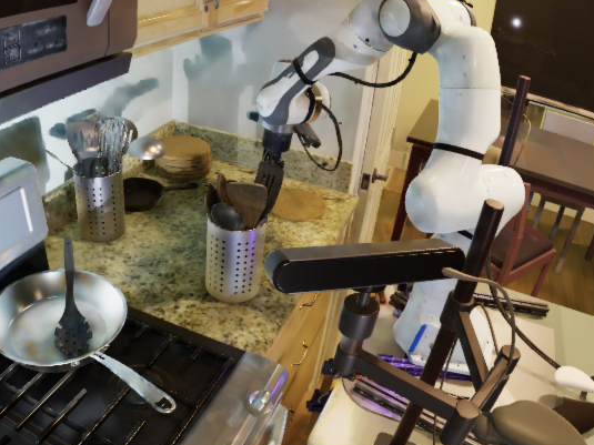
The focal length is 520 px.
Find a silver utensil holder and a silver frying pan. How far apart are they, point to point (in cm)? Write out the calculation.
Silver utensil holder: at (212, 273), depth ≈ 106.9 cm
Silver frying pan: at (24, 300), depth ≈ 98.5 cm
Offset across the image ≈ 37.7 cm
Depth offset = 106.9 - 98.5 = 8.4 cm
Distance = √(offset across the image² + depth offset²) = √(37.7² + 8.4²) = 38.6 cm
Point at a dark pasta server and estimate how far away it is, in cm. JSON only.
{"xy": [68, 334], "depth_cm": 91.8}
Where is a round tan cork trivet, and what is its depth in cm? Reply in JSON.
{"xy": [306, 206], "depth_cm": 143.6}
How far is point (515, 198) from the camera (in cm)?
83.9
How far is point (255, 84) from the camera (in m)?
1.535
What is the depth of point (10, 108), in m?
0.588
